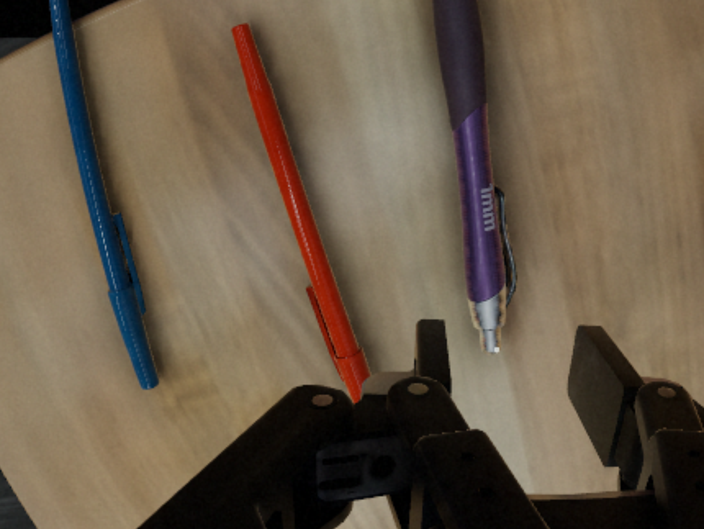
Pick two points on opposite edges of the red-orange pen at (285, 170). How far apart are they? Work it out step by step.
Real size ≈ 11.3 cm
Edge pixels: (237, 25), (348, 356)
Size in the image = √((348 - 237)² + (356 - 25)²) = 349 px
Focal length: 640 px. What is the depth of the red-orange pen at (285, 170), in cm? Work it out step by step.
Depth = focal length · real size / size in the image = 640 · 11.3 / 349 = 20.7 cm
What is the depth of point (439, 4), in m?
0.172
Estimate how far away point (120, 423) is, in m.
0.235
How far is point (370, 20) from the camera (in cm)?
18.5
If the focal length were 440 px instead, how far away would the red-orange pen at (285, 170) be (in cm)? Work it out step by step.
Depth = focal length · real size / size in the image = 440 · 11.3 / 349 = 14.2 cm
